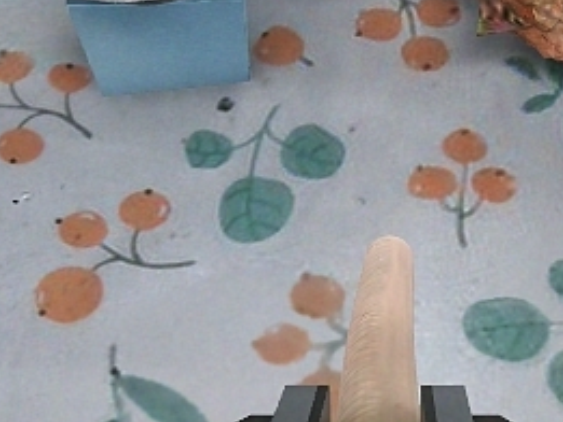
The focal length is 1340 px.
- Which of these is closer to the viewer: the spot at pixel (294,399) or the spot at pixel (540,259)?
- The spot at pixel (294,399)
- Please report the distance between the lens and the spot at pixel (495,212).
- 60.4 centimetres
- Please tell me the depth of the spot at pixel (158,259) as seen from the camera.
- 60.3 centimetres
